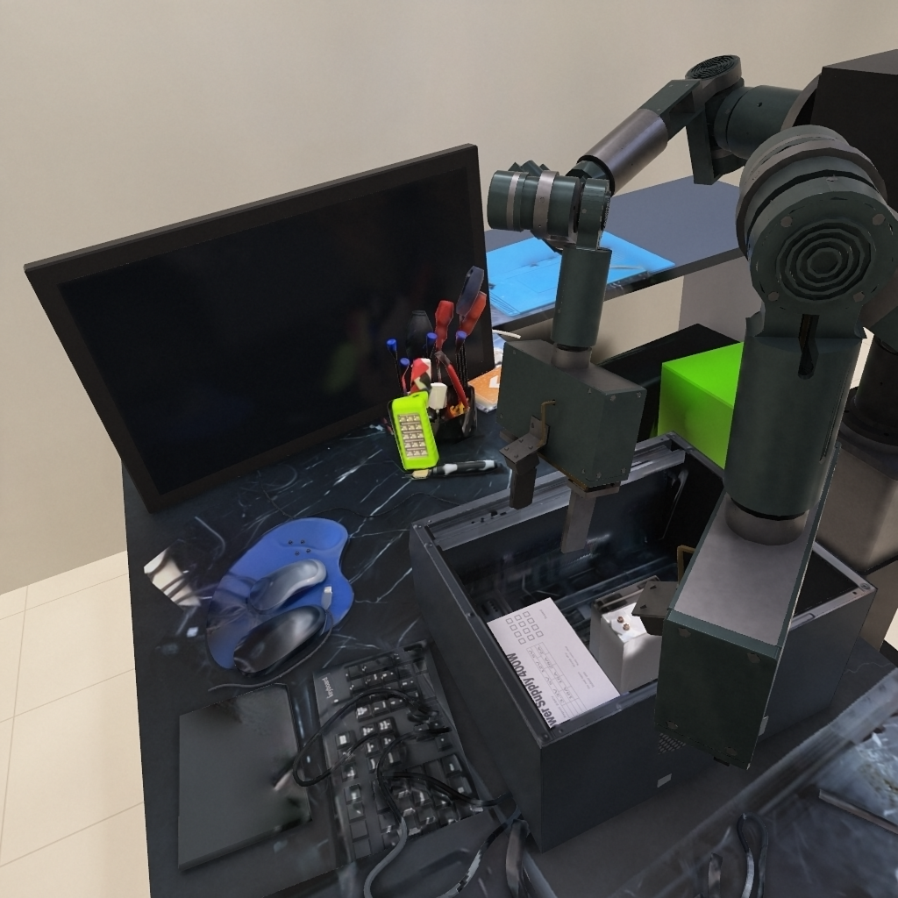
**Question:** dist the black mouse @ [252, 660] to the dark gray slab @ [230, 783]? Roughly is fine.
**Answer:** approx. 6 inches

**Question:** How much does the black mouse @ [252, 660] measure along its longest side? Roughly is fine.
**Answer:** approx. 5 inches

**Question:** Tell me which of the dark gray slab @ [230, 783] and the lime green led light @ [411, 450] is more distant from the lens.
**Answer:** the lime green led light

